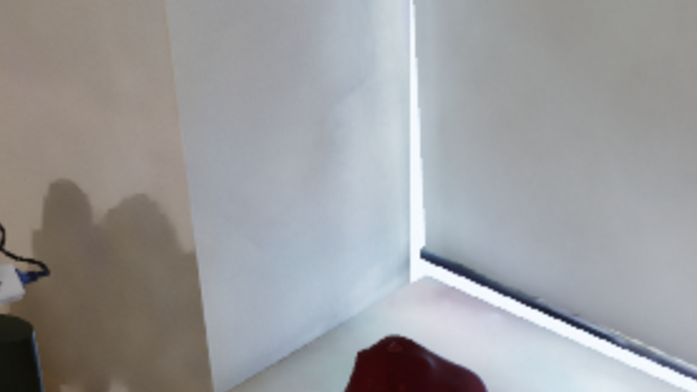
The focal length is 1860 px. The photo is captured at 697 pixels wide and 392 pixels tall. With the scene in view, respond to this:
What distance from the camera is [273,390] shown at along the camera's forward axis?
227.1 centimetres

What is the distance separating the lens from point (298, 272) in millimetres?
2304

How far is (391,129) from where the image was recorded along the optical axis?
234.7 cm

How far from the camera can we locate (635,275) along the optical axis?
2177 millimetres

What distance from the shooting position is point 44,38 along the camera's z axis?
2225mm

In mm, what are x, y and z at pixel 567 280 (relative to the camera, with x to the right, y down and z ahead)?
(267, 103, 2267)

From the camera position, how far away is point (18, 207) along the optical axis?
7.974 ft

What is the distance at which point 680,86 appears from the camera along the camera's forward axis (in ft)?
6.610

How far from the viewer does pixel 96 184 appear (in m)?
2.268

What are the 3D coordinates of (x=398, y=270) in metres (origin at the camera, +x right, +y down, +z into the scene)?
(0.066, 0.097, 2.444)

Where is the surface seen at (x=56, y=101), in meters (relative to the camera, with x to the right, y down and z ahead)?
(-0.349, -0.113, 2.260)

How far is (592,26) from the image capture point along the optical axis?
6.810 feet
